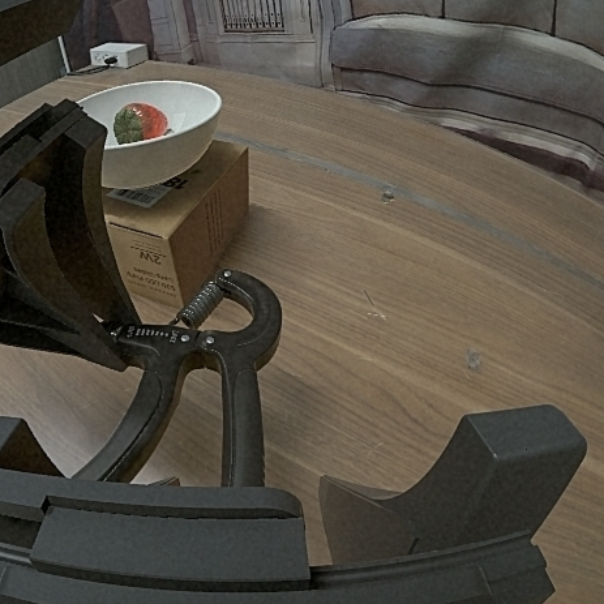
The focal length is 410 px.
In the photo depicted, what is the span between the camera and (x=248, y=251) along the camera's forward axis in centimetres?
40.6

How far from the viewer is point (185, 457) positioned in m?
0.266

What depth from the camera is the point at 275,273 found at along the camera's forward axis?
0.390 metres

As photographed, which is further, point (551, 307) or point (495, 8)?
point (495, 8)

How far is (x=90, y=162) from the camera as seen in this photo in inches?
5.81

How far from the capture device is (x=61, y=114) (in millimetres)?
141

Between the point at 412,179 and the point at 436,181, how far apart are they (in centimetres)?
3.6

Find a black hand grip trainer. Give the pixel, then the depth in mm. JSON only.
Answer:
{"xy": [140, 345], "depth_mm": 197}

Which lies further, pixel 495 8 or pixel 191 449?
pixel 495 8

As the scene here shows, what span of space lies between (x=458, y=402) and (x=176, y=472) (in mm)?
226

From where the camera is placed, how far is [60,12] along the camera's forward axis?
0.353 feet

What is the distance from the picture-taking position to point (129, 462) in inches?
6.25

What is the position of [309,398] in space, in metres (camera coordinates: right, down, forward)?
(0.007, 0.073, 0.308)

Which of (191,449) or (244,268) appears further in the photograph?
(244,268)

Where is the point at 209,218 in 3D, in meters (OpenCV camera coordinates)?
(-0.079, -0.072, 0.343)

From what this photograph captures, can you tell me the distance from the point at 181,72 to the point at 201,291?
0.751 metres

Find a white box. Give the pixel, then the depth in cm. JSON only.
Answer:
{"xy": [118, 59], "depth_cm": 77.7}

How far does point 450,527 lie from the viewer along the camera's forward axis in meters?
0.057

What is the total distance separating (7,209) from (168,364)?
0.362 feet
